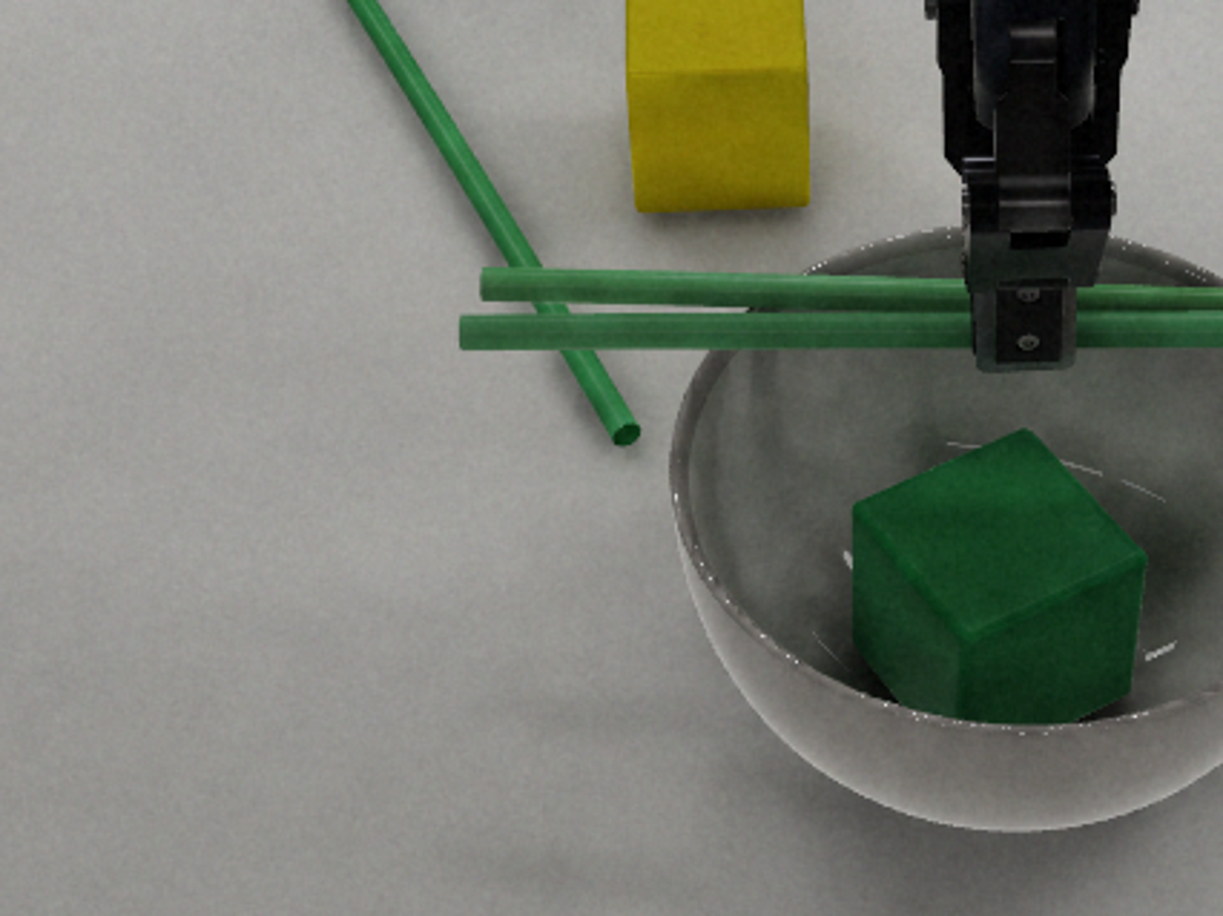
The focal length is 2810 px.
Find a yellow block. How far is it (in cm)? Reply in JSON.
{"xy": [747, 110], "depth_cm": 76.8}
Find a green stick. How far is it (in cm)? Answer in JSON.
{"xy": [859, 325], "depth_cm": 60.9}
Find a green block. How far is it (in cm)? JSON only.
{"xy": [951, 624], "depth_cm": 61.5}
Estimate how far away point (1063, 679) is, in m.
0.64
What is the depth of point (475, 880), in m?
0.64
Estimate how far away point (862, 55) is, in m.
0.84
